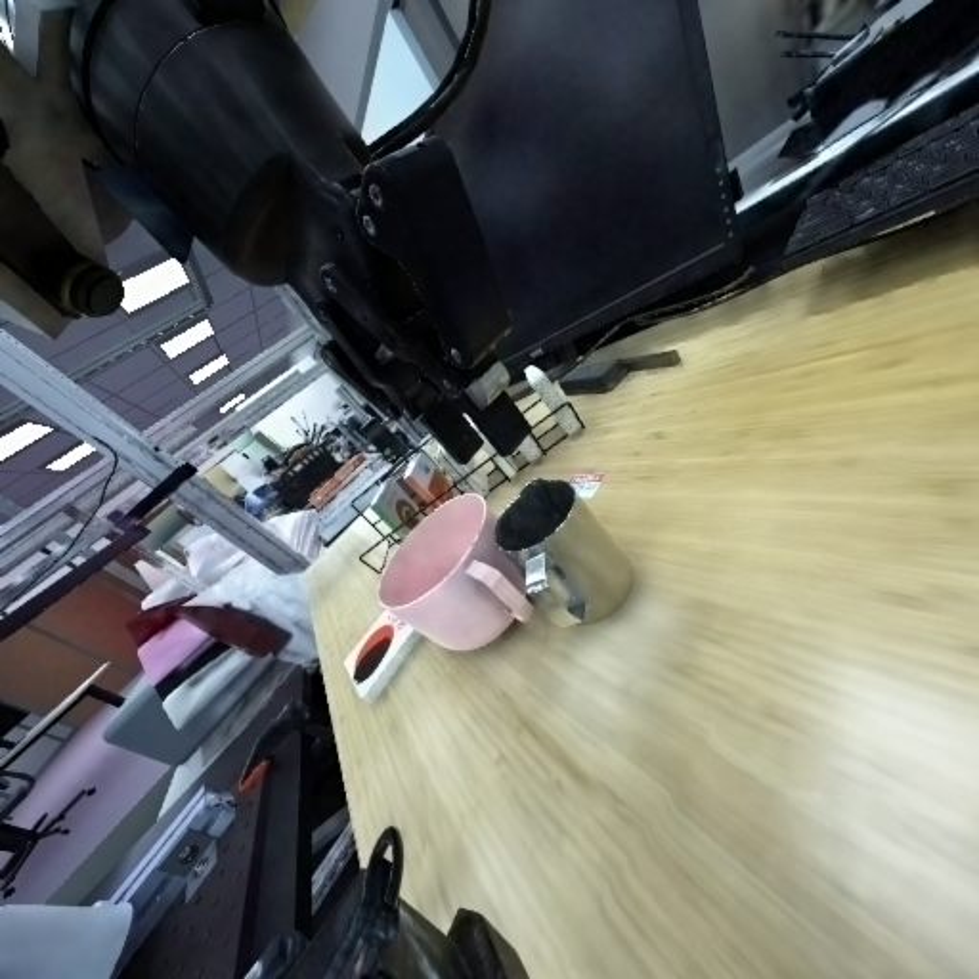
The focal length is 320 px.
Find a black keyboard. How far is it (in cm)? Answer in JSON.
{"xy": [930, 176], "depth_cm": 25.0}
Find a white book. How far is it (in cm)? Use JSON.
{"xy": [383, 635], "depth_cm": 37.0}
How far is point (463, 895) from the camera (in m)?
0.167
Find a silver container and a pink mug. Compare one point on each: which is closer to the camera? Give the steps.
Silver container: at (555, 574), depth ≈ 20.9 cm
Pink mug: at (456, 576), depth ≈ 23.1 cm
Depths: 20.9 < 23.1
Answer: silver container
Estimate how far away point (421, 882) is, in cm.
18.3
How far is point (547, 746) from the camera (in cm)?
19.3
